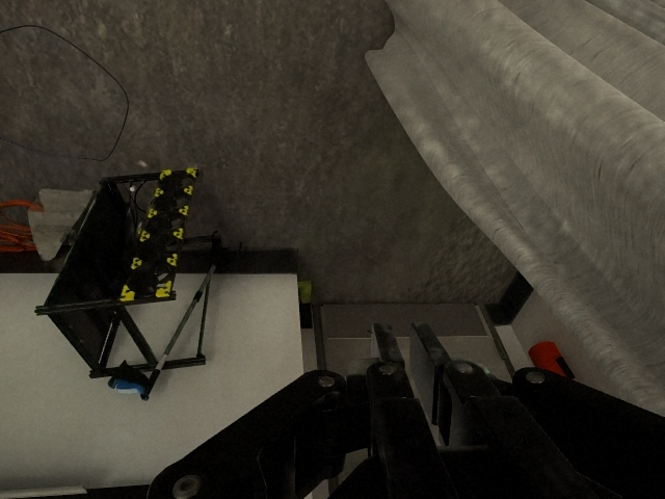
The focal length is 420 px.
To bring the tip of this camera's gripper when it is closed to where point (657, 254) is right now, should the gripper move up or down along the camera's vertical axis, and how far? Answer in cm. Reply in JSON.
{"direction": "up", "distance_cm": 3.6}

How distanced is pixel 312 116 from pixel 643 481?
1.526 meters

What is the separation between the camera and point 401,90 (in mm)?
890

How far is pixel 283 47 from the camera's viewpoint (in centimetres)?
135.7

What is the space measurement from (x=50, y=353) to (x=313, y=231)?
42.24 inches

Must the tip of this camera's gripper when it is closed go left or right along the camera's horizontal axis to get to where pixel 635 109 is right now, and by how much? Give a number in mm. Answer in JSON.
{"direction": "right", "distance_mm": 239}

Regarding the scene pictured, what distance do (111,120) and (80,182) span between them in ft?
1.018

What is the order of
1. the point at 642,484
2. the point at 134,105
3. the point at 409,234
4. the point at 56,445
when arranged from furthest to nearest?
the point at 409,234, the point at 134,105, the point at 56,445, the point at 642,484

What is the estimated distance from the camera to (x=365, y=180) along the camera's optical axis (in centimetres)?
173.5

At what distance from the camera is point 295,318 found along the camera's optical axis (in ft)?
5.471

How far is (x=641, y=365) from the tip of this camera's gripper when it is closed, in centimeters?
23.3

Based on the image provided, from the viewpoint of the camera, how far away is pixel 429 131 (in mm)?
696

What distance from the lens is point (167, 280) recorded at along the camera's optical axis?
1.231 meters

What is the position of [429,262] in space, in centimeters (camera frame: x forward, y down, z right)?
(210.7, 6.5, 48.3)

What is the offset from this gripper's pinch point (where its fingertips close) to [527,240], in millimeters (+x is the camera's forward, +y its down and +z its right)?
(255, -49, 170)

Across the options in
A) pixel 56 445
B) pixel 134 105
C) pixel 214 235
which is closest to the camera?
pixel 56 445

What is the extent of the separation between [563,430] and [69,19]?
1578mm

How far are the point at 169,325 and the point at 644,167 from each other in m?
1.540

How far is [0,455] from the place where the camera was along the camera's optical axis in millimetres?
1186

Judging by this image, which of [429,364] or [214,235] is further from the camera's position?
[214,235]

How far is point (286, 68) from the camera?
1.402m

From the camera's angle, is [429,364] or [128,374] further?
[128,374]

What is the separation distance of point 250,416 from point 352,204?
67.97 inches

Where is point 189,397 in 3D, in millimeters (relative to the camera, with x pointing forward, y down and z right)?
(1376, 481, -464)

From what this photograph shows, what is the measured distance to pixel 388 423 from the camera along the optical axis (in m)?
0.094

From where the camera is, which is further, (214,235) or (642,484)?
(214,235)

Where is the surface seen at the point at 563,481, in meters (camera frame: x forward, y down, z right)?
(0.078, 0.042, 0.042)
